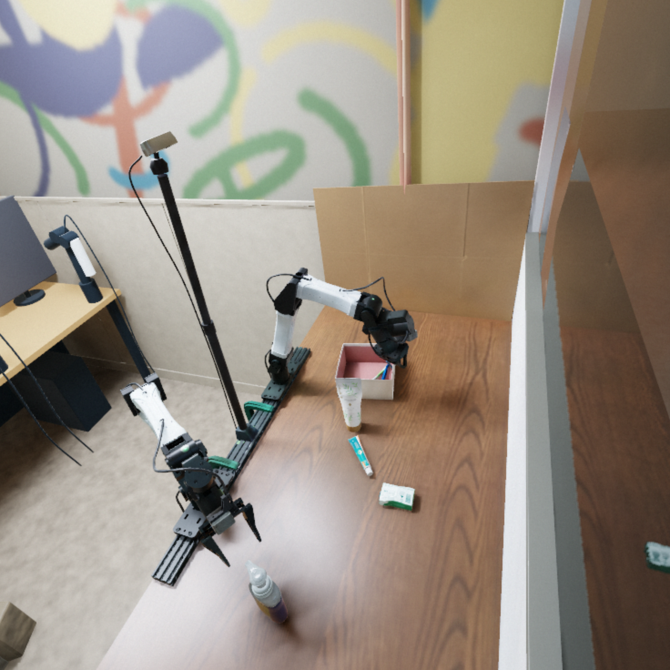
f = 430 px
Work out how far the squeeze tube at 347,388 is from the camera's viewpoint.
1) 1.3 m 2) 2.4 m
1)
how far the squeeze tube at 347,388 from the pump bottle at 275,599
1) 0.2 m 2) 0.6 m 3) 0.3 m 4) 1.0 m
2)
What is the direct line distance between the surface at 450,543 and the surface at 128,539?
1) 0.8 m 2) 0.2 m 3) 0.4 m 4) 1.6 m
4)
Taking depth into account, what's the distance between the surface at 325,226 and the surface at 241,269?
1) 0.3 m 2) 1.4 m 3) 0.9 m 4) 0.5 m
4)
